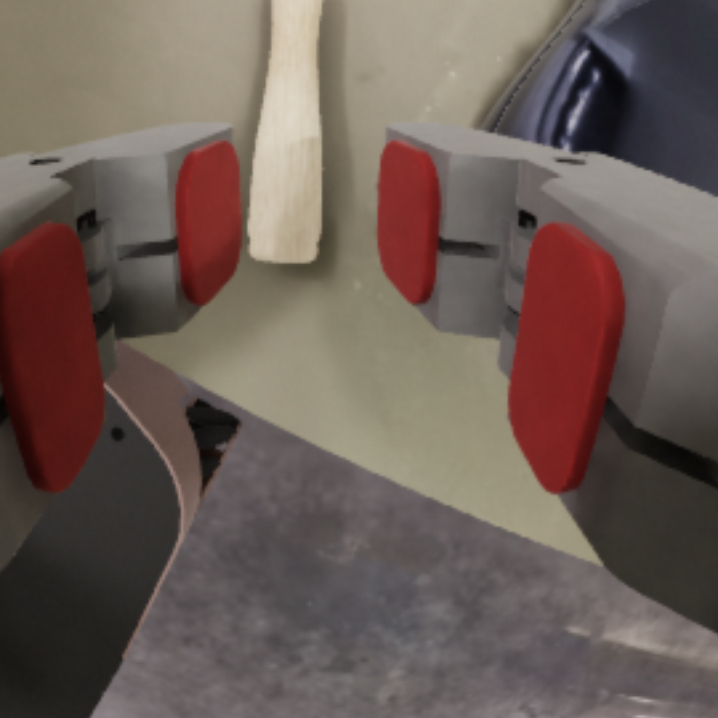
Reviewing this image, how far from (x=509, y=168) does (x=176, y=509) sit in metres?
0.453

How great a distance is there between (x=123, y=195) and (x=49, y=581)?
1.688ft

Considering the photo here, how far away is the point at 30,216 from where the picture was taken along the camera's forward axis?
58 mm

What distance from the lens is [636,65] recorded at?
147mm

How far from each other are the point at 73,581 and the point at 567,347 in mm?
544

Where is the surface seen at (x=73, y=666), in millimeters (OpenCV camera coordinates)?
(-267, 315, 492)

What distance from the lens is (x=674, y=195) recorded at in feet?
0.225

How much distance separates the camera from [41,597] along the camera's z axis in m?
0.481

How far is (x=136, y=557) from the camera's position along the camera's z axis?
48.3cm

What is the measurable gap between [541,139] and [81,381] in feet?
0.426

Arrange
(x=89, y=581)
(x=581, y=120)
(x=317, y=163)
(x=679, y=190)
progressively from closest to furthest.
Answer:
(x=679, y=190), (x=581, y=120), (x=317, y=163), (x=89, y=581)

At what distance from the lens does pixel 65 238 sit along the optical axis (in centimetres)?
6.3

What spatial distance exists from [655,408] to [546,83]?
126 mm

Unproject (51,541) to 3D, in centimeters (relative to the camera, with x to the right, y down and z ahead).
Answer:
(-26.8, 17.5, 47.5)

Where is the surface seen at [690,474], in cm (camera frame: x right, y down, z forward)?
(3.2, 1.2, 5.2)

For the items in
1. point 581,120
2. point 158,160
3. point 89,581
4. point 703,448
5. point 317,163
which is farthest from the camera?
point 89,581

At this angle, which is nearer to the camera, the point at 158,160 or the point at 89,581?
the point at 158,160

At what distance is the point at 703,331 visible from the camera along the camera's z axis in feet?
0.153

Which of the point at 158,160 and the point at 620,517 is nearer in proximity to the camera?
the point at 620,517

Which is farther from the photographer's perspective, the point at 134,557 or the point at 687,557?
the point at 134,557

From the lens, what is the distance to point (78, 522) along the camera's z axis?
475mm

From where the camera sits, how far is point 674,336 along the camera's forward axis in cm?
4.9

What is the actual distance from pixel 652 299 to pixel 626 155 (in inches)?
4.80
